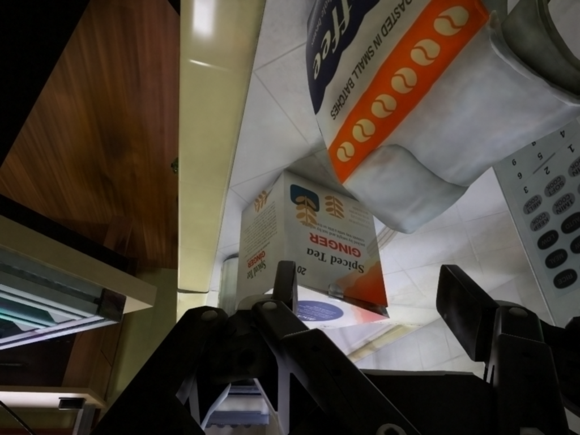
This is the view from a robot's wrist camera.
real distance the point at x=191, y=99 to the point at x=85, y=28 (centimeters): 118
the point at x=555, y=104 depth from viewpoint (centimeters): 11
estimated depth of the point at x=85, y=28 (centimeters): 119
